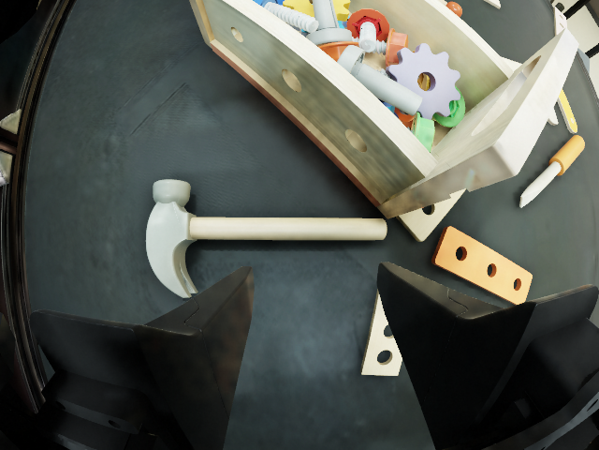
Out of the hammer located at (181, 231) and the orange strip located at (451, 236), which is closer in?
The hammer

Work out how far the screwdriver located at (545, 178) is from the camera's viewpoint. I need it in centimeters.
18.8 cm

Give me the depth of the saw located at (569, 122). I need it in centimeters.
20.8 cm

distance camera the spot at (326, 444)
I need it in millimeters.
178 mm

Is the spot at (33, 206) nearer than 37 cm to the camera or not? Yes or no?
Yes

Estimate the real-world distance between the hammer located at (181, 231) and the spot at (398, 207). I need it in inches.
5.2 in

